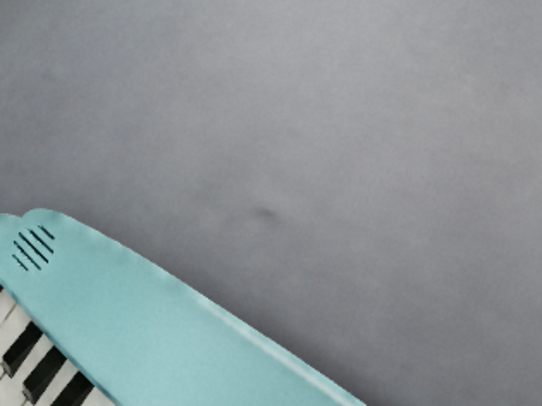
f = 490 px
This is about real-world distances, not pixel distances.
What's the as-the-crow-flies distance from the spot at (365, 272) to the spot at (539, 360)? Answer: About 6.5 centimeters apart.
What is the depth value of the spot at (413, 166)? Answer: Approximately 18.3 centimeters.
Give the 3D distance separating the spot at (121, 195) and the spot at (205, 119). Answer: Around 5.1 centimeters, point to point.
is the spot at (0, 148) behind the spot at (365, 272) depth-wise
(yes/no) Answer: yes
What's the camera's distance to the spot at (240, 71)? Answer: Estimated at 23.5 centimeters.
